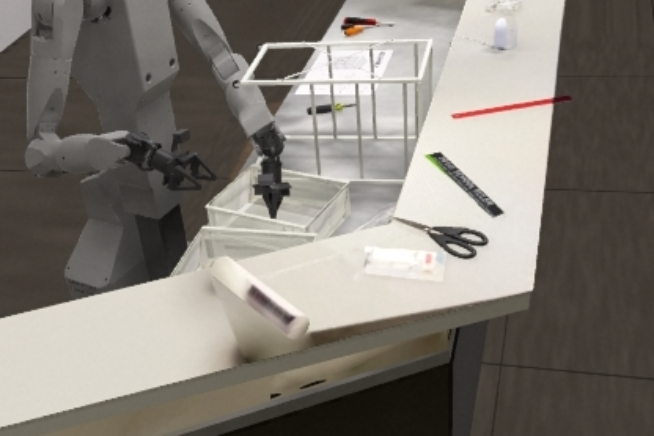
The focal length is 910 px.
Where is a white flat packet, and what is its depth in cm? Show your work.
Location: (409, 263)
Edge pixels: (363, 259), (444, 267)
Apparent span = √((444 - 363)² + (267 - 259)²) = 81 px
Actual span ≈ 16.2 cm
Distance = focal length × actual span / apparent span = 910 × 16.2 / 81 = 182.0 cm
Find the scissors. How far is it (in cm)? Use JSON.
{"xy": [439, 233], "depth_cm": 187.4}
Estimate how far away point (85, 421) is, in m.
1.630
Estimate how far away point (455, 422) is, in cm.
228.0
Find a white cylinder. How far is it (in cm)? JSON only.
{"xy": [260, 296], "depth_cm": 171.1}
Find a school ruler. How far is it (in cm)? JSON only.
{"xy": [492, 208], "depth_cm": 192.7}
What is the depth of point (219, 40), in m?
2.868
